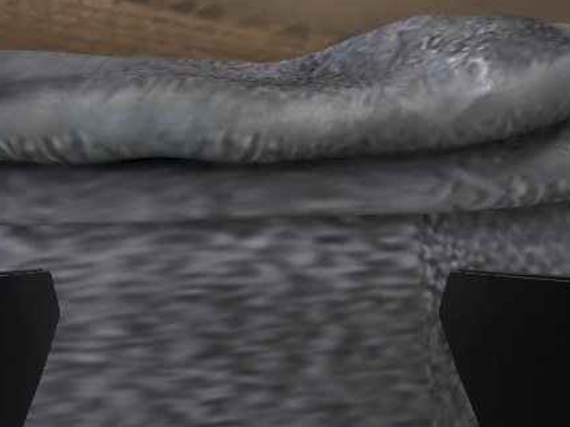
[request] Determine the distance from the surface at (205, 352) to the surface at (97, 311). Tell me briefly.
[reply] Just about 3 cm.
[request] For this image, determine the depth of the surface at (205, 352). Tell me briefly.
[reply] Looks like 14 cm.
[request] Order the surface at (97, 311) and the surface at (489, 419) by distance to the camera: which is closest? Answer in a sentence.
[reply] The surface at (489, 419) is nearer the lens.
